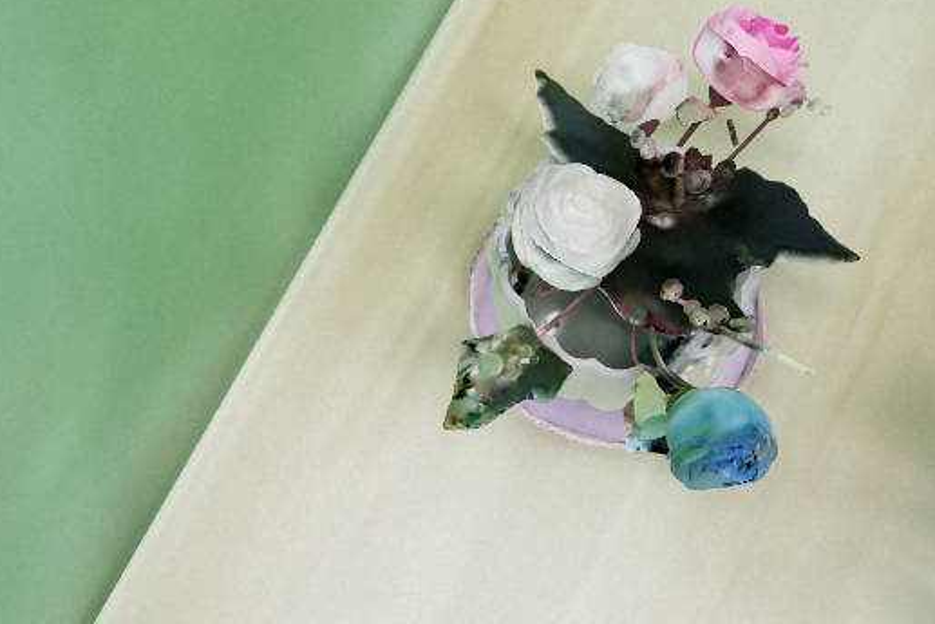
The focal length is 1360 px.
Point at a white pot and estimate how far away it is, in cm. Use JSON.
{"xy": [608, 281], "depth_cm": 41.9}
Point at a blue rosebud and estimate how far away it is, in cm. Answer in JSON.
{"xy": [711, 451], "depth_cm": 37.2}
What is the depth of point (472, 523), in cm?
52.4
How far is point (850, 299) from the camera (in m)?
0.535
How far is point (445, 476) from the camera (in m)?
0.531
